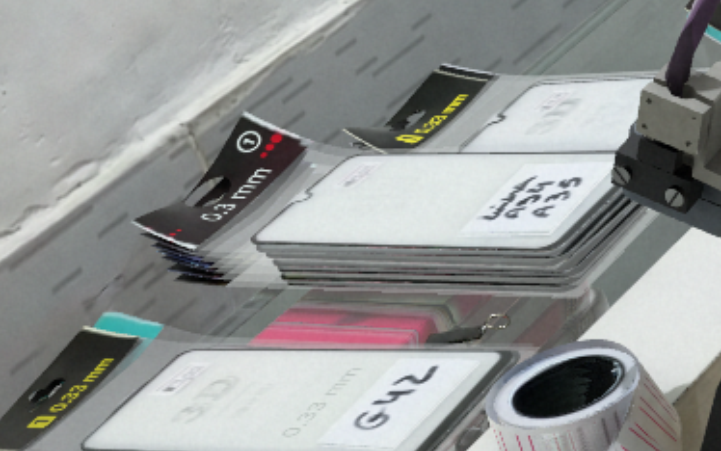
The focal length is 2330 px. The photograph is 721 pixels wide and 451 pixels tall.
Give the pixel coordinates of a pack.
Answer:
[430,199]

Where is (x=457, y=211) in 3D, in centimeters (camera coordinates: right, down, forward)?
(3.8, -0.6, 90.1)

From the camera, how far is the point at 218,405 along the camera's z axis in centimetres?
85.4

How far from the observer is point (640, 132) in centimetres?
66.0

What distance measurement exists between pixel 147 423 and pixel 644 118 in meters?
0.279

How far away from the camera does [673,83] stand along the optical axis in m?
0.654

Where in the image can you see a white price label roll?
[552, 405]

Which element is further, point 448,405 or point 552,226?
point 552,226

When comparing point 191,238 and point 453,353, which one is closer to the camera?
point 453,353

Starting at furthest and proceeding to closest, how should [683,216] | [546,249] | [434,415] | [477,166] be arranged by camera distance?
[477,166] > [546,249] > [434,415] > [683,216]

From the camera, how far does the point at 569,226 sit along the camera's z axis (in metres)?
0.853

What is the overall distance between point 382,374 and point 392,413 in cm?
3.3

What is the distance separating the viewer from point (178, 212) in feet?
3.237

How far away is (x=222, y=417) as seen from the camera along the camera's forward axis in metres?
0.845

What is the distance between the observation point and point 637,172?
0.676 m

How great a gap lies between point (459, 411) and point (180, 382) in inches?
5.52

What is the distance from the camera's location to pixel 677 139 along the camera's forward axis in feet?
2.145

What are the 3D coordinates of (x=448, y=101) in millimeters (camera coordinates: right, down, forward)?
(40, -56, 1059)

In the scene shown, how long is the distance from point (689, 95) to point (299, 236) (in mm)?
303
